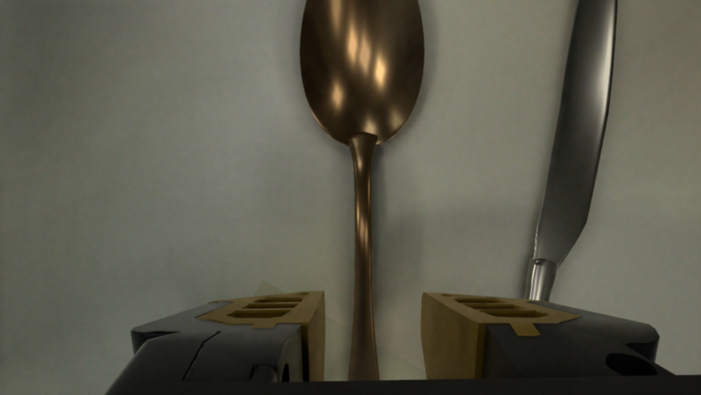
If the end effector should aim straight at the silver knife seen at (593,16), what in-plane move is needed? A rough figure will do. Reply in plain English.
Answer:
8 cm to the right and 9 cm up.
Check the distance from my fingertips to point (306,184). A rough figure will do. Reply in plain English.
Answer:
Point (306,184) is 6 cm away.
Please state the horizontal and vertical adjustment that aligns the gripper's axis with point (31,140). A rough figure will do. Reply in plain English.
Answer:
In gripper coordinates, pointing the fingers straight at point (31,140) calls for a shift of 13 cm to the left and 5 cm up.
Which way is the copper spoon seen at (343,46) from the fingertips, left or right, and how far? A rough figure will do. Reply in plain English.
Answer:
About 1 cm to the left, I think.
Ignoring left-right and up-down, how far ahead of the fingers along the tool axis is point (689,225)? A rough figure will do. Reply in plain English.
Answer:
Roughly 4 cm.
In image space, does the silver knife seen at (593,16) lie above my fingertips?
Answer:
Yes.
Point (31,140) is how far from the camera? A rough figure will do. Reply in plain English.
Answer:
It's roughly 17 cm from the lens.
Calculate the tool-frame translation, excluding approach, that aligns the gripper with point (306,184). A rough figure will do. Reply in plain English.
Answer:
The gripper should go 2 cm to the left and 3 cm up.
